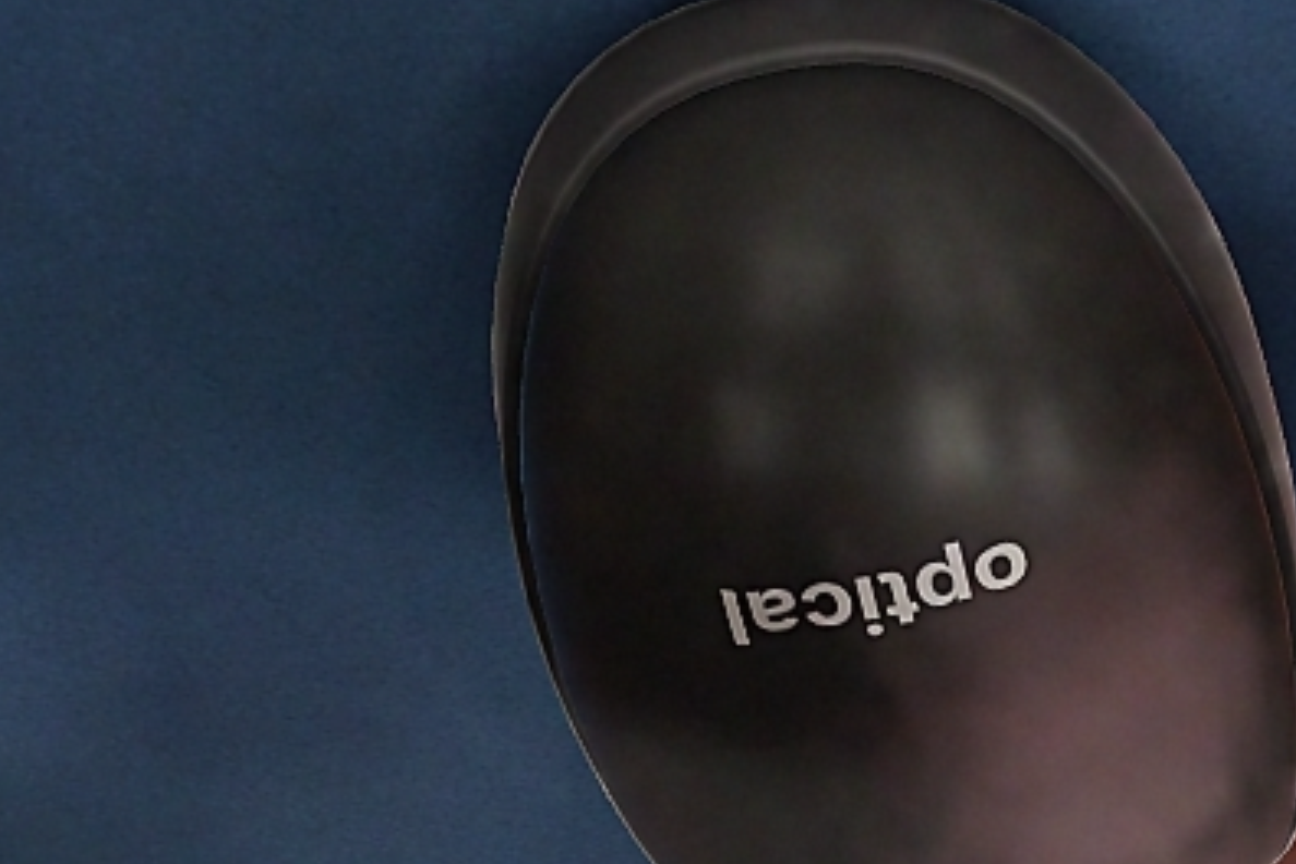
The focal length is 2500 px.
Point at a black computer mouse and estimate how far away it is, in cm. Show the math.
Location: (931, 256)
Edge pixels: (523, 594), (1276, 406)
Size in pixels = sqrt((1276 - 523)^2 + (594 - 406)^2) = 776 px
Actual size ≈ 5.8 cm
Distance from the camera = focal length * actual size / size in pixels = 2500 * 5.8 / 776 = 18.7 cm
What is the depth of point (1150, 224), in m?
0.18
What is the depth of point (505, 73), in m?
0.19
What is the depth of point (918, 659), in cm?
17.6
